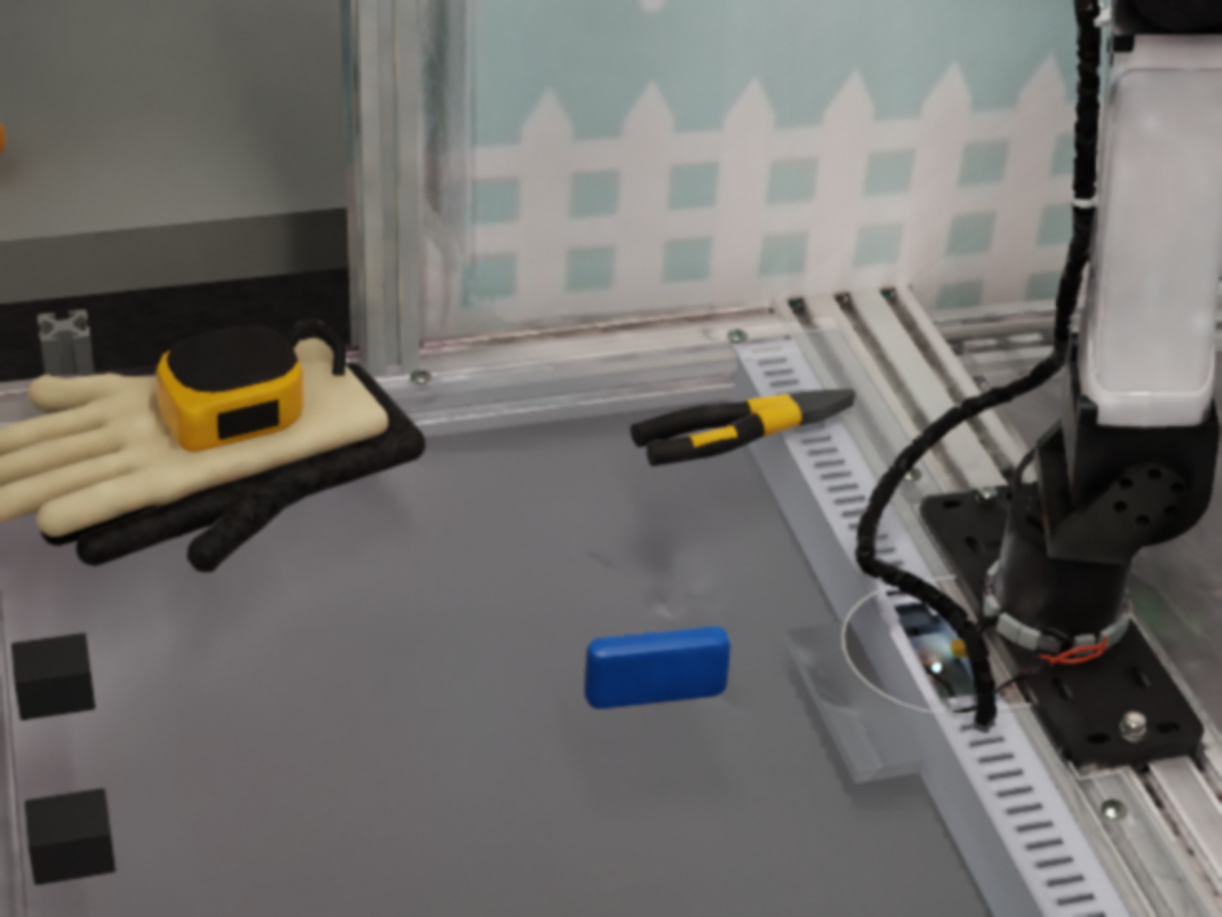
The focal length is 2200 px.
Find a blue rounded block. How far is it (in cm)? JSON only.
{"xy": [611, 658], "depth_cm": 100.9}
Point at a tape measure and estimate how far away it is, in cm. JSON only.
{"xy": [205, 390], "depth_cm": 111.2}
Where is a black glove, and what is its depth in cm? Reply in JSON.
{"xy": [231, 501], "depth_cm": 111.5}
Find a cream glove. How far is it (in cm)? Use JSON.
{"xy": [119, 430], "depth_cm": 112.8}
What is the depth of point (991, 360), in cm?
131.2
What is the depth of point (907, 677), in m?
1.069
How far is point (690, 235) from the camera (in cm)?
128.3
